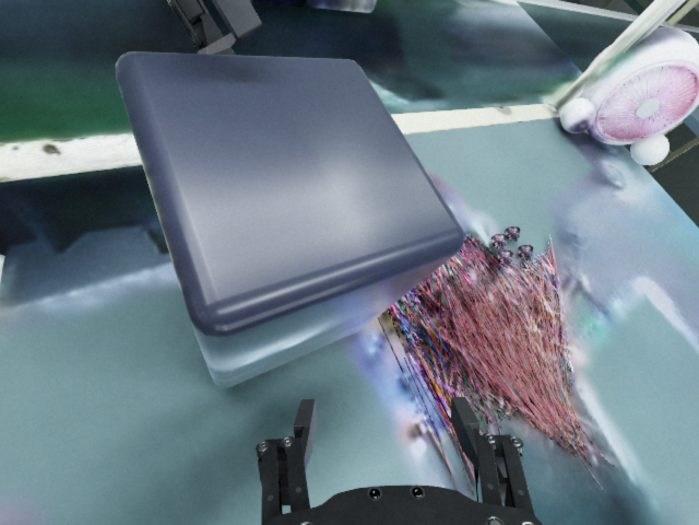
Distance of the dark rounded box at pixel (268, 264) from the lens (inches)?
Around 5.3 inches
Distance of pixel (673, 481) from the lens (inches)?
Around 14.8 inches
Distance of pixel (395, 512) from the lens (inches)?
Around 4.2 inches
Distance of pixel (367, 288) from the lens (inches)?
Around 6.3 inches
Distance of pixel (314, 62) from the lens (inches)?
Around 8.1 inches
